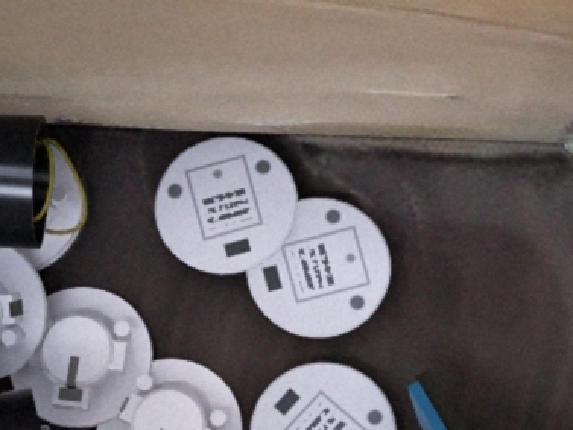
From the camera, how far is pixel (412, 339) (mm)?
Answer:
807
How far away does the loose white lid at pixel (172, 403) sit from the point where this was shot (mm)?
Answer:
792
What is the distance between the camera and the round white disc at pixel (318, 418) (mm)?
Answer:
791
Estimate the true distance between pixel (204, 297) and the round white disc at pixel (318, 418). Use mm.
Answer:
48
